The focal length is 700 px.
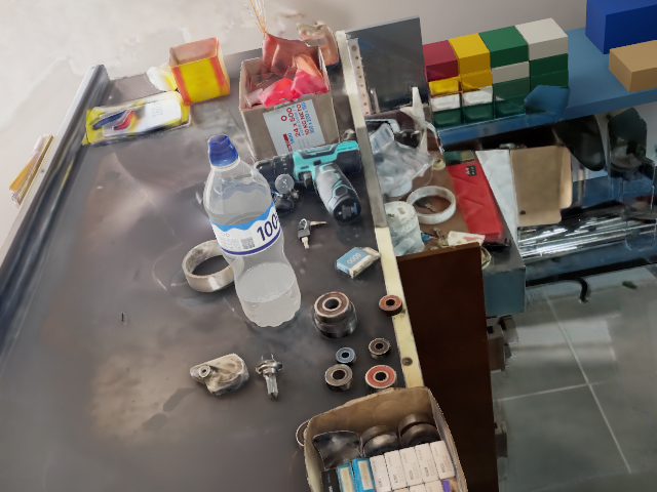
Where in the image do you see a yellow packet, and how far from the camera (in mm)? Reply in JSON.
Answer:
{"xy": [176, 115], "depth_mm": 1481}

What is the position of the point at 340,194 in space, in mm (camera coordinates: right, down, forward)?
(18, -80, 1083)

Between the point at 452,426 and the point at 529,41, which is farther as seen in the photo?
the point at 529,41

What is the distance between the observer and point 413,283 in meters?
1.174

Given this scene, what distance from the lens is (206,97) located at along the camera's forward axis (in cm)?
153.8

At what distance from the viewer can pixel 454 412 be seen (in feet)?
4.566

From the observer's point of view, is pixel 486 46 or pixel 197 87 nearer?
pixel 197 87

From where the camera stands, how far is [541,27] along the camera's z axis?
1840 mm

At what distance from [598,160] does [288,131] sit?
3.888ft

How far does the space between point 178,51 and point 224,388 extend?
3.137ft

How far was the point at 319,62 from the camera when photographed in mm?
1346

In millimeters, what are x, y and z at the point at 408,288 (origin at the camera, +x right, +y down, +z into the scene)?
(133, 71, 1180)

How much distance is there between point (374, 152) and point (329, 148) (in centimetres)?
19.9

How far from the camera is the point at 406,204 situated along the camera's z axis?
1.203 metres

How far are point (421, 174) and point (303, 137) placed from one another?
0.243m

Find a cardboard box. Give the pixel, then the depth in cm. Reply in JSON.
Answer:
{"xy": [276, 139], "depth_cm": 125.5}

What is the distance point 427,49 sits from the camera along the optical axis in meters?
1.865

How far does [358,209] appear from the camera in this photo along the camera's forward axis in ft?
3.567

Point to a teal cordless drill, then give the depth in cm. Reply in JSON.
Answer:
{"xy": [309, 168], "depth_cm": 116.4}

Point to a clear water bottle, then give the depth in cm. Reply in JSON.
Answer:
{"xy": [234, 217], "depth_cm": 82.4}

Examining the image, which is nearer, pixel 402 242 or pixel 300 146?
pixel 402 242
